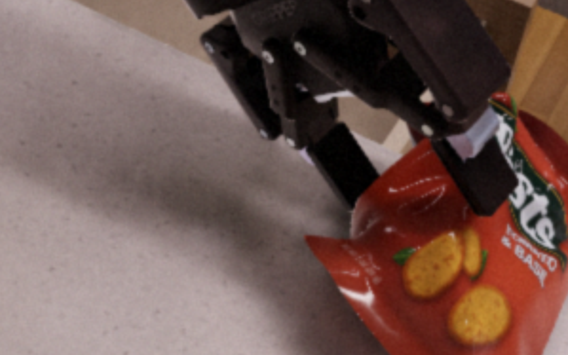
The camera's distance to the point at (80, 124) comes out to 44.2 cm.
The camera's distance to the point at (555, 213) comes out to 37.8 cm.
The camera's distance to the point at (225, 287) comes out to 39.0 cm.
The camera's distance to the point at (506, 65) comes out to 28.8 cm.
